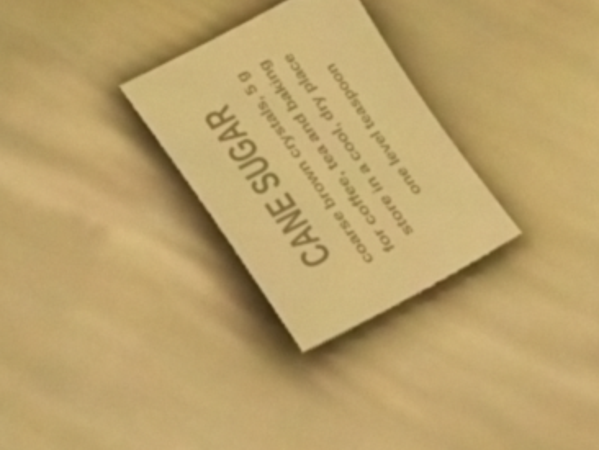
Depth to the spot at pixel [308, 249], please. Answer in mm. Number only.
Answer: 521
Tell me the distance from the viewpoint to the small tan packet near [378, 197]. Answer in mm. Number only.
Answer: 525
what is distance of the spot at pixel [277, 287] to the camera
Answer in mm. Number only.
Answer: 519
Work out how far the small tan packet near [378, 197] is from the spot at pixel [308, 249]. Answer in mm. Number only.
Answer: 15
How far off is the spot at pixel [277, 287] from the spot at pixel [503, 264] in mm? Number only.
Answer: 39
